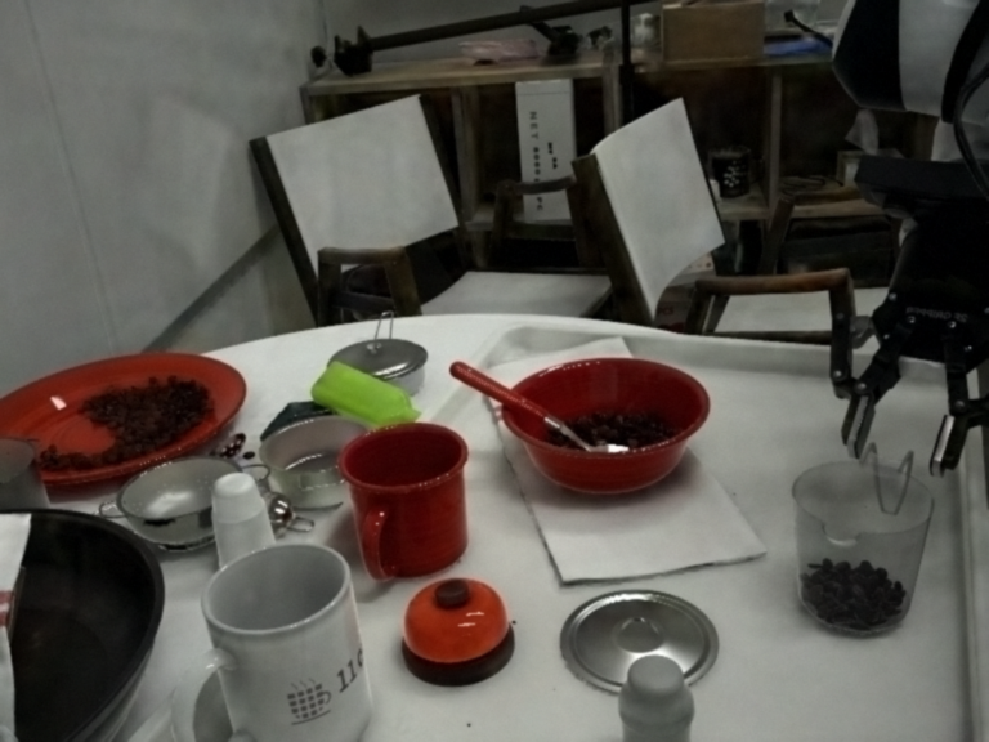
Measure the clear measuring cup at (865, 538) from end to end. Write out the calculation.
Real span ≈ 10.9 cm
Edges: (861, 457), (870, 633)
Apparent span = sqrt((870 - 861)^2 + (633 - 457)^2) = 176 px
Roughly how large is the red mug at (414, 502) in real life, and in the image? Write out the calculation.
Real span ≈ 11.4 cm
Edges: (394, 425), (433, 574)
Apparent span = sqrt((433 - 394)^2 + (574 - 425)^2) = 154 px
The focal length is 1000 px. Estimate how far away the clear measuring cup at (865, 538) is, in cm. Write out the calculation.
Distance = focal length * real span / apparent span = 1000 * 10.9 / 176 = 61.9 cm
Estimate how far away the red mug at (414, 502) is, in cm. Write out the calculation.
Distance = focal length * real span / apparent span = 1000 * 11.4 / 154 = 74.0 cm
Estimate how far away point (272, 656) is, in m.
0.519
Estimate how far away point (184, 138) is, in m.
1.704
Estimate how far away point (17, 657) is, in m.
0.662
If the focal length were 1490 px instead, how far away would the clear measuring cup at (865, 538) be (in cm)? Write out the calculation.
Distance = focal length * real span / apparent span = 1490 * 10.9 / 176 = 92.3 cm
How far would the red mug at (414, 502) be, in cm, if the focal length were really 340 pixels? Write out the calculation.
Distance = focal length * real span / apparent span = 340 * 11.4 / 154 = 25.2 cm
